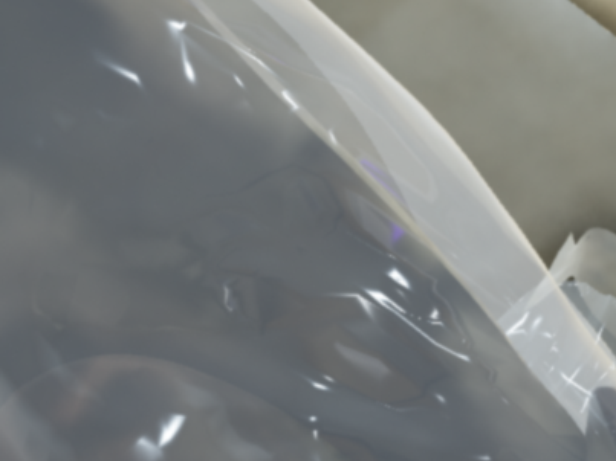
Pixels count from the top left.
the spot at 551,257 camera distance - 32.0cm.
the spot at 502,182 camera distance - 31.2cm.
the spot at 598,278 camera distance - 30.8cm.
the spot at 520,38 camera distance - 29.5cm.
